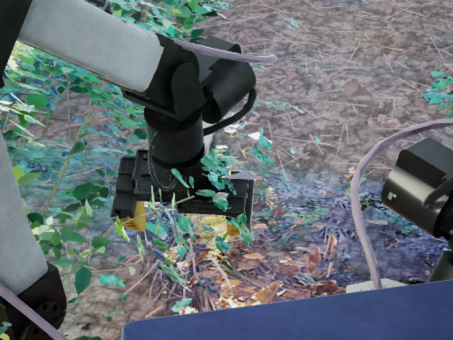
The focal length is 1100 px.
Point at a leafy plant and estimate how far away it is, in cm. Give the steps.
Position in the image: (217, 178)
Edge pixels: (208, 178), (226, 170)
Size in pixels = √((226 − 208)² + (178 − 170)²) = 20 px
Real size ≈ 2.0 cm
Depth = focal length × real size ÷ size in pixels = 1100 × 2.0 ÷ 20 = 110.0 cm
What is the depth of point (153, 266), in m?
1.283
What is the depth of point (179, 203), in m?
1.160
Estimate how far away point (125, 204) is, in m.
1.180
